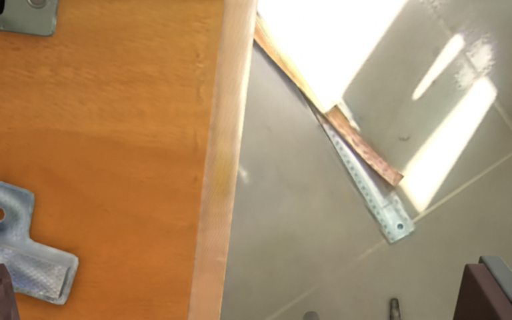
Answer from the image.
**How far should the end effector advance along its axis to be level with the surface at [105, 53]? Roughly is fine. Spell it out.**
eleven centimetres

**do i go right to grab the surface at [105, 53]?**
no

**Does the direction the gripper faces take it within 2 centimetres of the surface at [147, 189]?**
no

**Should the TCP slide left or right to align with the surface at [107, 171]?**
left

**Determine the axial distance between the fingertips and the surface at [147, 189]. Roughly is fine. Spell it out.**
nine centimetres

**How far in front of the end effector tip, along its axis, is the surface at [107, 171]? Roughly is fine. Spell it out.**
nine centimetres

